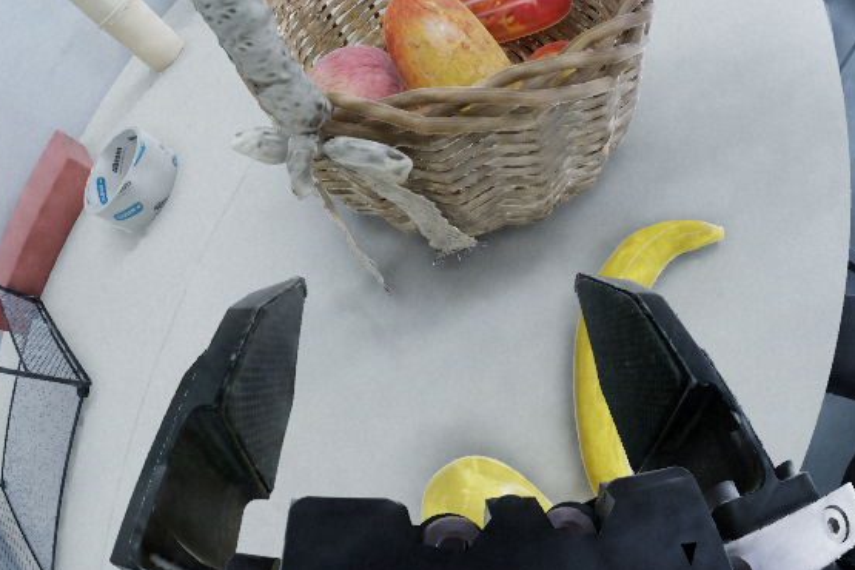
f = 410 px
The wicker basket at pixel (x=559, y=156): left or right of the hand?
The wicker basket at pixel (x=559, y=156)? right.
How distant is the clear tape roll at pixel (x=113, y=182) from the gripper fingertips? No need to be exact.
roughly 15in
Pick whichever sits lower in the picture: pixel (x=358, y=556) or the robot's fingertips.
In the picture, pixel (x=358, y=556) appears lower than the robot's fingertips.
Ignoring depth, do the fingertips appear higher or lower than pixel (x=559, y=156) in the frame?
In the frame, the fingertips appear lower than pixel (x=559, y=156).
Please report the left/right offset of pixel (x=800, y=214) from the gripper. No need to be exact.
8in right to line up with pixel (x=800, y=214).
